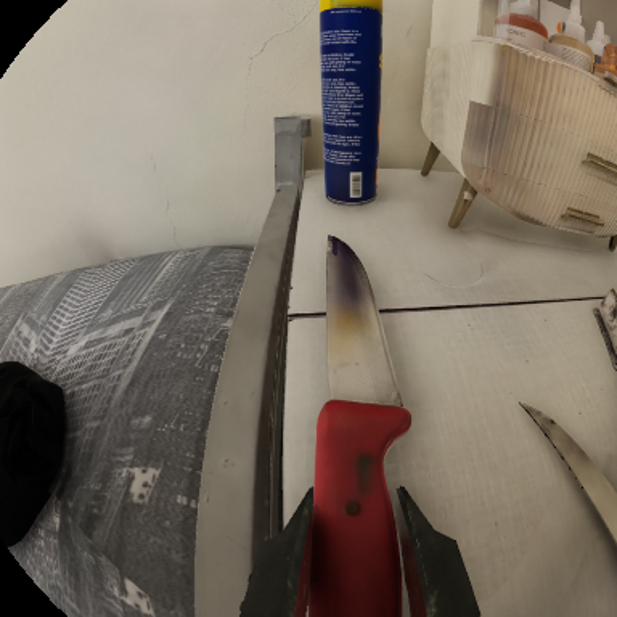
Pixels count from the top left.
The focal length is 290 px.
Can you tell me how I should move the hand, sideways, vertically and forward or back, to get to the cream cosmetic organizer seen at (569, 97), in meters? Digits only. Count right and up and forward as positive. (0.160, 0.217, 0.069)
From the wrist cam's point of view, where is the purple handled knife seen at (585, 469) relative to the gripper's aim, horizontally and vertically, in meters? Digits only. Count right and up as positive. (0.126, -0.020)
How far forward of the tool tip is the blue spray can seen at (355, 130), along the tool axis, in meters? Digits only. 0.168
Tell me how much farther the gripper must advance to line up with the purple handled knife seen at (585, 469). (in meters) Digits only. 0.005
